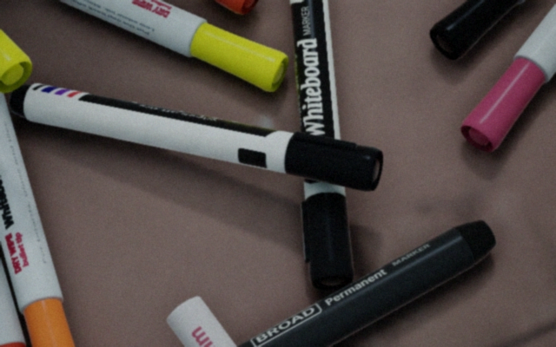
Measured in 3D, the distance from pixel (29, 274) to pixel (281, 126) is 11.3 cm.
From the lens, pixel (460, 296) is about 52.0 cm away.
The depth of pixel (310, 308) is 50.5 cm.
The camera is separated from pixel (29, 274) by 51.5 cm.
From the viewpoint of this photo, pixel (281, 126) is 55.2 cm away.
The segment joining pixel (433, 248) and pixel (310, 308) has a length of 4.9 cm.
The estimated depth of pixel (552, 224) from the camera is 53.0 cm.
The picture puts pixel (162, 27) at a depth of 55.6 cm.
